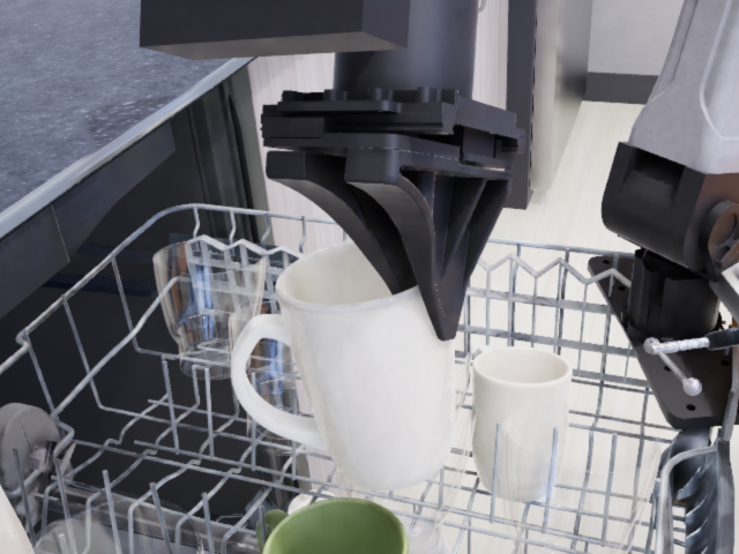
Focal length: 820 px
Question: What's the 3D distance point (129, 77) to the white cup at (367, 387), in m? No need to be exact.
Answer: 0.41 m

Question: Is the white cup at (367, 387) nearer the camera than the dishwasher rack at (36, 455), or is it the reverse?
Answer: the white cup

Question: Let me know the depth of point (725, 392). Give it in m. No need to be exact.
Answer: 0.54 m

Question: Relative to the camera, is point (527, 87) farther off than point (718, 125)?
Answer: yes

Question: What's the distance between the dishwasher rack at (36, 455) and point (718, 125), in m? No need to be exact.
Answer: 0.53 m

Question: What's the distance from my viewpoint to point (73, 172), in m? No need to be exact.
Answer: 0.52 m

